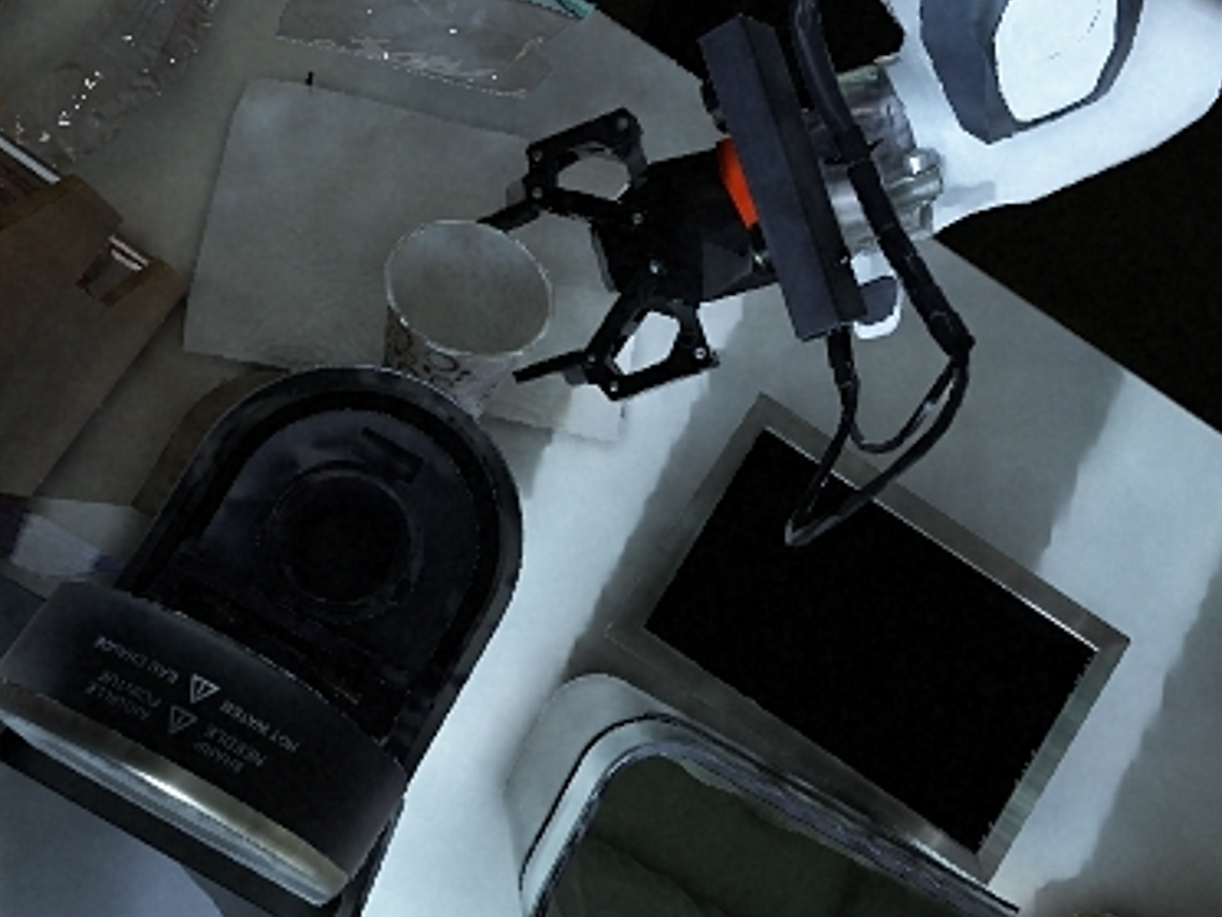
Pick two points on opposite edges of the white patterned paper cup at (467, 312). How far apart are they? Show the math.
Real size: about 8.3 cm
Endpoints: (384, 268), (531, 346)
Size in pixels = sqrt((531 - 384)^2 + (346 - 268)^2) = 166 px
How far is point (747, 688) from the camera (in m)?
0.942
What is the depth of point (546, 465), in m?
0.647
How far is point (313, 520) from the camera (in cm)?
38.4
